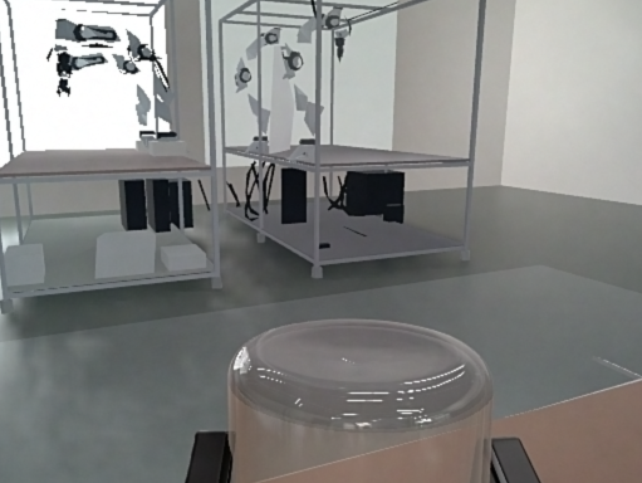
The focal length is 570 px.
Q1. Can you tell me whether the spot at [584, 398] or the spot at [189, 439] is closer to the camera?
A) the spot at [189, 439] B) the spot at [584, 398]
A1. B)

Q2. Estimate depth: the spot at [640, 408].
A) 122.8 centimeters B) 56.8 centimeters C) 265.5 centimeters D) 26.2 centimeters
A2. B)

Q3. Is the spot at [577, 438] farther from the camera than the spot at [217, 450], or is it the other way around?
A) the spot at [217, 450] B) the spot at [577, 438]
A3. B)

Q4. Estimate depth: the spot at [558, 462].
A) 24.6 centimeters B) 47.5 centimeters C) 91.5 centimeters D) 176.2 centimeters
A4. B)

